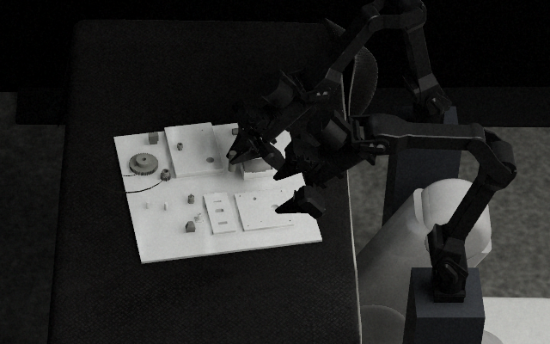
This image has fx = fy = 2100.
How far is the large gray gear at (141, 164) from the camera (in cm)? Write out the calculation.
True size ≈ 6.3 cm
Edge pixels: (128, 164), (157, 164)
Size in pixels = 157 - 128 = 29 px
Distance from the camera = focal length × true size / size in pixels = 2100 × 6.3 / 29 = 456.2 cm
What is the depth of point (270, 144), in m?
4.411
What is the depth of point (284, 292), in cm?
430.4
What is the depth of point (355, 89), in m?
4.917
